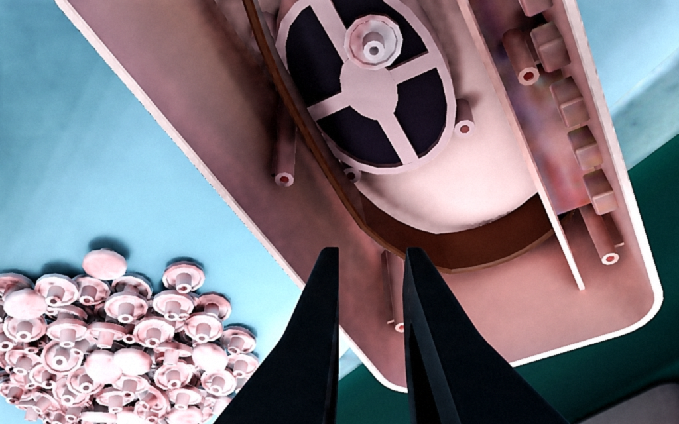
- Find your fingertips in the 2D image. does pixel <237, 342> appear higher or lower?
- Lower.
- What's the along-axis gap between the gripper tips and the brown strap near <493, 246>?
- 71mm.
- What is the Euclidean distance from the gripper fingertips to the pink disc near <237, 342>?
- 162mm.
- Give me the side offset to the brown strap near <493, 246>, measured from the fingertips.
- 47mm right.
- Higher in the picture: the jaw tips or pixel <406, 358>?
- The jaw tips.
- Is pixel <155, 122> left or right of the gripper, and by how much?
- 66mm left.
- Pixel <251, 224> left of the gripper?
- Yes.
